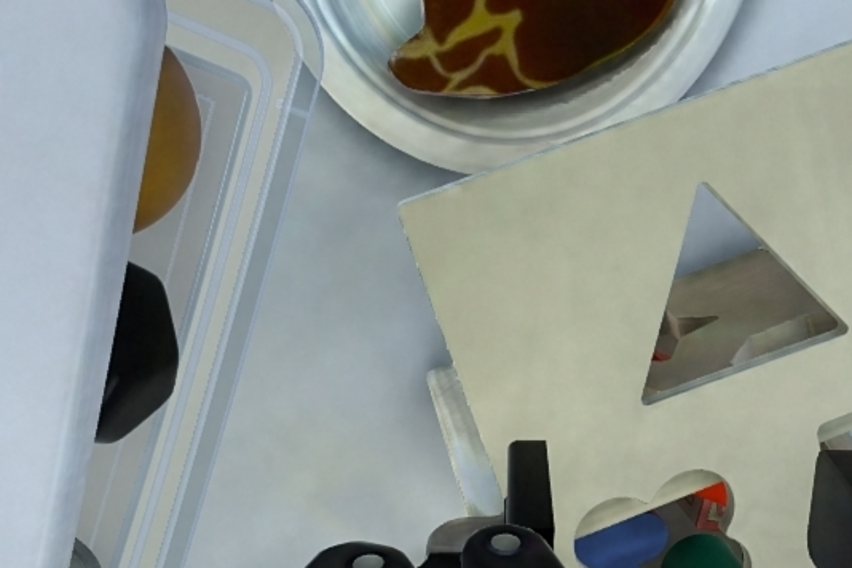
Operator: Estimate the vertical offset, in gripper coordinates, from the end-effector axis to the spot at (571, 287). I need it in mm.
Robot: You'd move 32 mm up.
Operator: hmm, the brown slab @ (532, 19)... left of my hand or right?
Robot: Confirmed: left.
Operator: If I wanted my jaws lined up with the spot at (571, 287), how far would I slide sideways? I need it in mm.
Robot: Maybe 19 mm to the left.
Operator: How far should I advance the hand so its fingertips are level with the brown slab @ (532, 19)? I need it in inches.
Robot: About 6 in along the axis.
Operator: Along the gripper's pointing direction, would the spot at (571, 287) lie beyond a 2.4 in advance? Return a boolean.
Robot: False
